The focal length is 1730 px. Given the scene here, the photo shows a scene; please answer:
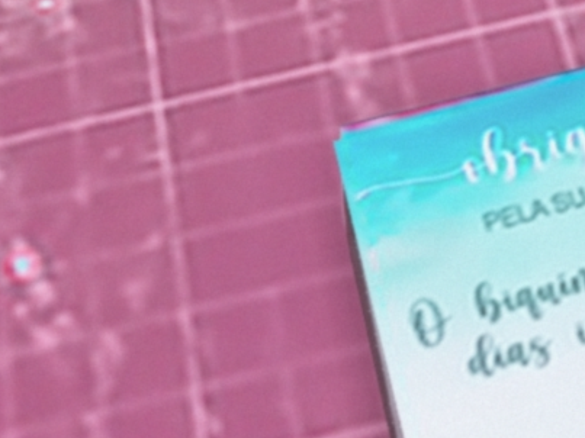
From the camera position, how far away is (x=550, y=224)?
6.94 inches

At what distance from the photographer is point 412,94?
209 millimetres

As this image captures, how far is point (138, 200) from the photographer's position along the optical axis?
0.208 metres

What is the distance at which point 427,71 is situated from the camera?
8.30 inches

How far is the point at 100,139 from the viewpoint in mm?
214

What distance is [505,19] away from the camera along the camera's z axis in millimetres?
213

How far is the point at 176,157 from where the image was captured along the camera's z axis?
0.691 feet

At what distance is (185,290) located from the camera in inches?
7.87

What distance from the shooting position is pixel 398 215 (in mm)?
181

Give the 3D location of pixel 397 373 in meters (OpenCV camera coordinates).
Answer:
(0.010, 0.015, 0.170)
